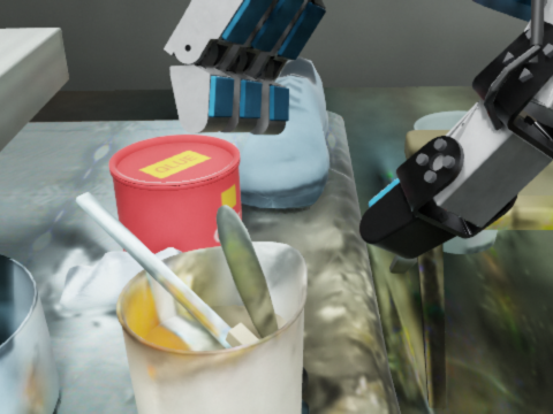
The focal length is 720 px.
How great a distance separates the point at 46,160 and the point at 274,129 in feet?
1.698

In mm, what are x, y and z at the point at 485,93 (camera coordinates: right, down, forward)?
(67, -37, 232)

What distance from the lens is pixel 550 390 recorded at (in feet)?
4.364

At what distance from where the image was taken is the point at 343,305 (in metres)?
0.524

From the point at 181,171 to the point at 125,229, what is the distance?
20.7 cm

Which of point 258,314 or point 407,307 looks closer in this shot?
point 258,314

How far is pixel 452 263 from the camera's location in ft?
5.700

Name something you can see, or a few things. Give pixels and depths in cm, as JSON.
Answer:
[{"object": "grey-green utensil", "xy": [247, 269], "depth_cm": 36.7}, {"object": "brush", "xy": [126, 236], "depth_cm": 37.5}]

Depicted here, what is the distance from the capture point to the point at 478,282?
166.2 centimetres

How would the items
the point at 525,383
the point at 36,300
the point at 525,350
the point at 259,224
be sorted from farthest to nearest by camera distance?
the point at 525,350 > the point at 525,383 > the point at 259,224 > the point at 36,300

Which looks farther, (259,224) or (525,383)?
(525,383)

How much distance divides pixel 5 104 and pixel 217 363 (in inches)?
8.92

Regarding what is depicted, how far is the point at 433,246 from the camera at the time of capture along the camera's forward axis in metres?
0.266

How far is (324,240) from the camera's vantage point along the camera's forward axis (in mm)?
620

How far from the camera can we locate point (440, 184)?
23.7 cm

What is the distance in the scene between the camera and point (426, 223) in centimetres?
25.2

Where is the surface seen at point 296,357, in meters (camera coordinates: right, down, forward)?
(0.010, 0.072, 0.343)

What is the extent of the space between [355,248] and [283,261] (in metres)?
0.221
